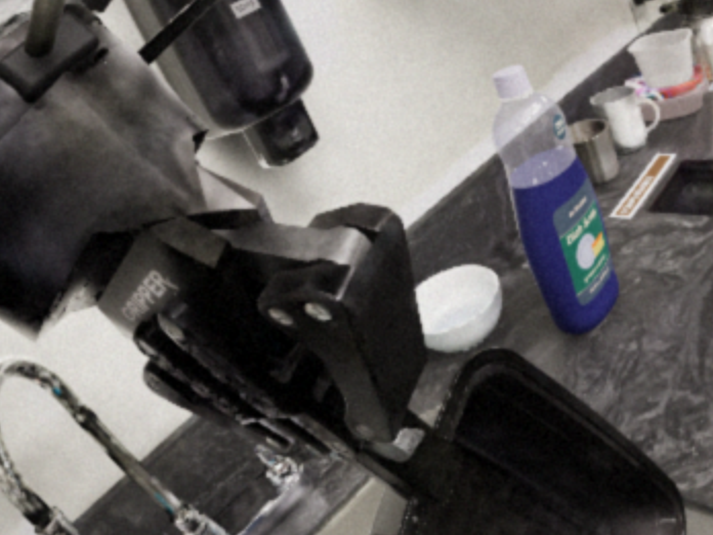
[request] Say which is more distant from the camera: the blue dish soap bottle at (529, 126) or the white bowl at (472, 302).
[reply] white bowl
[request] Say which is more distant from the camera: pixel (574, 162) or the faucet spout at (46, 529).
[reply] pixel (574, 162)
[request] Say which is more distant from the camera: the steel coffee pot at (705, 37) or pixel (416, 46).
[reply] steel coffee pot at (705, 37)
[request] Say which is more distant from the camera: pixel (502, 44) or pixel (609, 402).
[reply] pixel (502, 44)
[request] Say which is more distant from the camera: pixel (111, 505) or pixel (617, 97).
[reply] pixel (617, 97)
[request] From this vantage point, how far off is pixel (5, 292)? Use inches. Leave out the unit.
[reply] 4.3
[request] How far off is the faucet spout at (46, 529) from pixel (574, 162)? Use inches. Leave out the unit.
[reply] 19.5
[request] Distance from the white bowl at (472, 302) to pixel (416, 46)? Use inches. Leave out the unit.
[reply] 12.8
